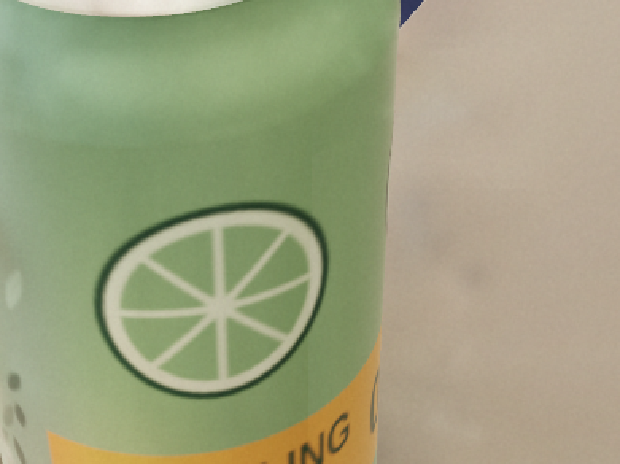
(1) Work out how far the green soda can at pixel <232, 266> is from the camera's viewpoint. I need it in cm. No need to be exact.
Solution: 18 centimetres or so.
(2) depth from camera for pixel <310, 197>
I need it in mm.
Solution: It's 180 millimetres away.
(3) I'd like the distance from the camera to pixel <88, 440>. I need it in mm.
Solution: About 203 millimetres from the camera.
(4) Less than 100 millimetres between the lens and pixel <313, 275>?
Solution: no
